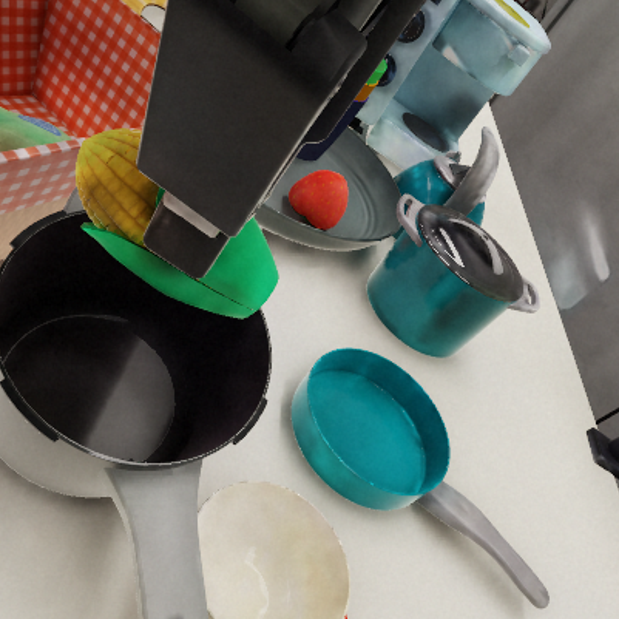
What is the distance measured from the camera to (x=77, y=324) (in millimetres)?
302

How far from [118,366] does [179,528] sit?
0.12 metres

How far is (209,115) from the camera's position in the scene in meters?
0.10

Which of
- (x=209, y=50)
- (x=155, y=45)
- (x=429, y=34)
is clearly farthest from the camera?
(x=429, y=34)

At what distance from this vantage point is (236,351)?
28.5 centimetres

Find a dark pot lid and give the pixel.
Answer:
(471,250)

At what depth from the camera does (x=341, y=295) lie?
0.48m

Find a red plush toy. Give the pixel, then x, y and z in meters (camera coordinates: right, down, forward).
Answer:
[324, 187], at (0.014, -0.105, 0.497)

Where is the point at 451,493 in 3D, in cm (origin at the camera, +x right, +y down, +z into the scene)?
(9.4, 12.1, 35.5)

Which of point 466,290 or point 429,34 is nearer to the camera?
point 466,290

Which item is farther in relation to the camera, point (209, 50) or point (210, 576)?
point (210, 576)

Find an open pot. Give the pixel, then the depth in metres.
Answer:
(48,365), 0.284 metres

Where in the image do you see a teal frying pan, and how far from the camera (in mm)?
(369, 432), 383 mm

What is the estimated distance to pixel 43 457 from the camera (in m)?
0.22

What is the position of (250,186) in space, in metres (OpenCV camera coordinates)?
(-0.011, -0.024, 0.114)

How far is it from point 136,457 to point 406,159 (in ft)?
1.85

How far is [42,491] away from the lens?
256 mm

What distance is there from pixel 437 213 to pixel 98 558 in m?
0.37

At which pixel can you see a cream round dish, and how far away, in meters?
(301, 570), 0.270 meters

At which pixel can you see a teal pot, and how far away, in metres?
(443, 311), 0.448 metres

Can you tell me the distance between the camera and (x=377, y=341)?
1.521 ft

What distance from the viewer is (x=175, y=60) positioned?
0.10 meters

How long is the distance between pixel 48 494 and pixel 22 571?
35mm
